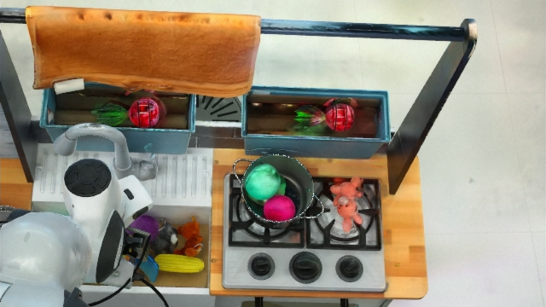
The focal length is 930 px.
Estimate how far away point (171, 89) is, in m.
1.390
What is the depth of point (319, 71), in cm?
251.3
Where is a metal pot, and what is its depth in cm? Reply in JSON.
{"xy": [300, 188], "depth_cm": 170.4}
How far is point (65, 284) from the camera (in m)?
1.057
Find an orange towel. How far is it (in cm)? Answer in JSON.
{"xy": [143, 50], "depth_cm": 131.1}
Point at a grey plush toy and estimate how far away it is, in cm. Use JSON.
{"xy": [165, 232], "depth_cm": 174.7}
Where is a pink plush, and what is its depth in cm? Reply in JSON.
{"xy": [351, 210], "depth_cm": 168.5}
